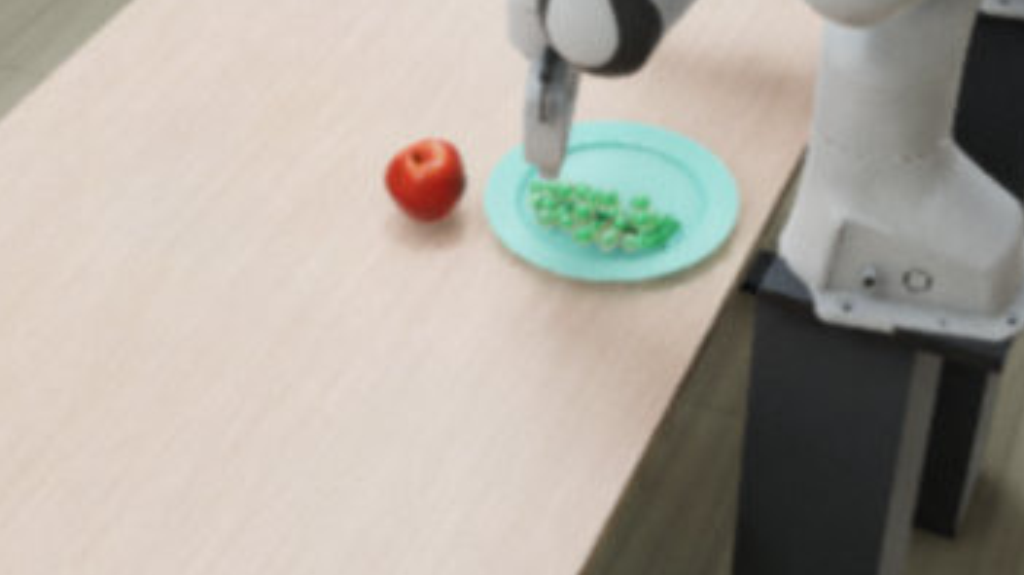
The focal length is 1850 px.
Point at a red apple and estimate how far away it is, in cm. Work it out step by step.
Position in the image: (424, 164)
Endpoints: (425, 140), (425, 224)
Size in pixels = 224 − 140 = 84 px
Real size ≈ 7.8 cm
Distance from the camera = focal length × real size ÷ size in pixels = 1850 × 7.8 ÷ 84 = 171.8 cm
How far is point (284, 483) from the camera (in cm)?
149.9
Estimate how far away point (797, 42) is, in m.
1.995
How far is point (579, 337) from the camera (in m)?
1.637
